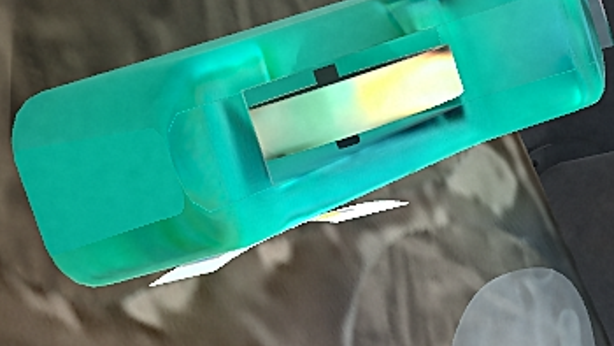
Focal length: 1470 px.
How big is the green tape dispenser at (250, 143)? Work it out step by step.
Actual size ~ 21.6 cm
Edge pixels: (31, 210), (611, 35)
Size in pixels = sqrt((611 - 31)**2 + (210 - 35)**2) = 606 px
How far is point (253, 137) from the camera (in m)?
0.443
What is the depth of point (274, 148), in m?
0.461
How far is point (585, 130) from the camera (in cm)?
126.0
